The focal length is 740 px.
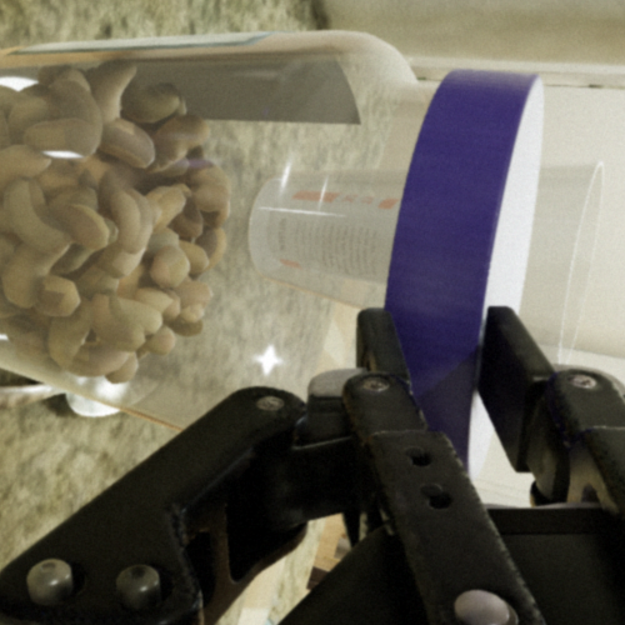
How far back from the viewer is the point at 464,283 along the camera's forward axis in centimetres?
15.8

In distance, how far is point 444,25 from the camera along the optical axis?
43.9cm

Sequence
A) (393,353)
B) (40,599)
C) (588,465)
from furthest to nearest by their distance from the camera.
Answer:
(393,353) > (588,465) > (40,599)

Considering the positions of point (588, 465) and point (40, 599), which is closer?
point (40, 599)

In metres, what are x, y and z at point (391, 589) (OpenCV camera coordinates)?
(0.009, 0.032, 0.084)

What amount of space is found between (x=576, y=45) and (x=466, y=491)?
39.6cm

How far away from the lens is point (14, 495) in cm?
30.2

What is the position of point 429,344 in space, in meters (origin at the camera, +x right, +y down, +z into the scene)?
(0.026, 0.007, 0.163)

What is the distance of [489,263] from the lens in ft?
0.513

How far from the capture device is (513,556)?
3.51 inches

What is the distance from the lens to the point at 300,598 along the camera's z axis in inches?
37.50

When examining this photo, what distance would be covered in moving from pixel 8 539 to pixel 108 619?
256mm

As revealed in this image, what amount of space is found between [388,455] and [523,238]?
147mm

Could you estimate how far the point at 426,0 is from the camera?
42.9cm

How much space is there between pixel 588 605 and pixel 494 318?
85 millimetres

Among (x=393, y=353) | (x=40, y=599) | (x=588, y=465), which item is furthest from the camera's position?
(x=393, y=353)

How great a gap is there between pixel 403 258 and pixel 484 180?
24 mm

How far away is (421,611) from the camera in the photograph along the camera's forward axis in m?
0.074

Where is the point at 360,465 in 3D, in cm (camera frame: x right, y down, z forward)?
(0.7, 2.3, 10.9)

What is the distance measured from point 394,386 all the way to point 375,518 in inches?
1.09

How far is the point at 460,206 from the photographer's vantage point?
160 millimetres
